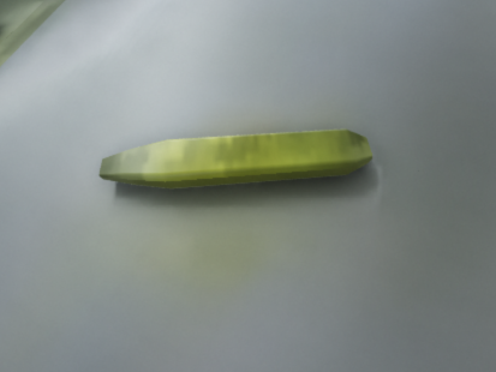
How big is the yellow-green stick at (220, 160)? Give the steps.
Physical size ≈ 12.1 cm
Edge pixels: (99, 168), (371, 151)
Size in the image = √((371 - 99)² + (168 - 151)²) = 273 px
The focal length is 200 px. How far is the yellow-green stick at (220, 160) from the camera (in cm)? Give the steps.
Depth = focal length · physical size / size in the image = 200 · 12.1 / 273 = 8.9 cm
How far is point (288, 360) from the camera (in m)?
0.07
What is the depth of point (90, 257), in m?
0.09
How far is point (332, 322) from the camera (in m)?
0.07
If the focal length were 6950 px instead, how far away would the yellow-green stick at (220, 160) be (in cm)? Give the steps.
Depth = focal length · physical size / size in the image = 6950 · 12.1 / 273 = 308.0 cm
